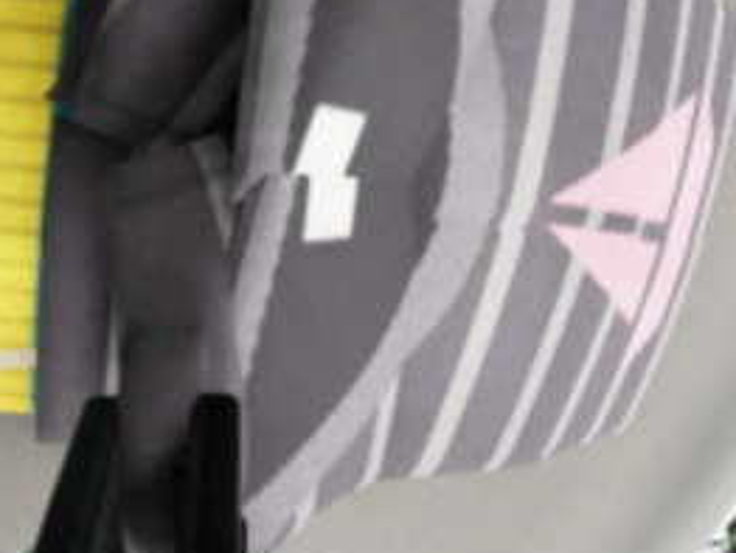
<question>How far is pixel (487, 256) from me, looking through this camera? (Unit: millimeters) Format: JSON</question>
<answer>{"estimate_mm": 133}</answer>
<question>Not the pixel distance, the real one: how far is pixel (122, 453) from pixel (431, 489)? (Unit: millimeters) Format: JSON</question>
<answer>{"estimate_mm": 180}</answer>
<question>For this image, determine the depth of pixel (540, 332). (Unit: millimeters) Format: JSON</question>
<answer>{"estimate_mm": 150}</answer>
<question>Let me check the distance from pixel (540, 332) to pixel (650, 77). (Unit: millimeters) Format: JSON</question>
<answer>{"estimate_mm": 73}</answer>
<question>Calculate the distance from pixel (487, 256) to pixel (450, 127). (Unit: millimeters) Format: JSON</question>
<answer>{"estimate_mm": 33}</answer>
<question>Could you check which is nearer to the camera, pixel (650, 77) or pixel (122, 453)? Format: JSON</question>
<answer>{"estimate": "pixel (122, 453)"}</answer>
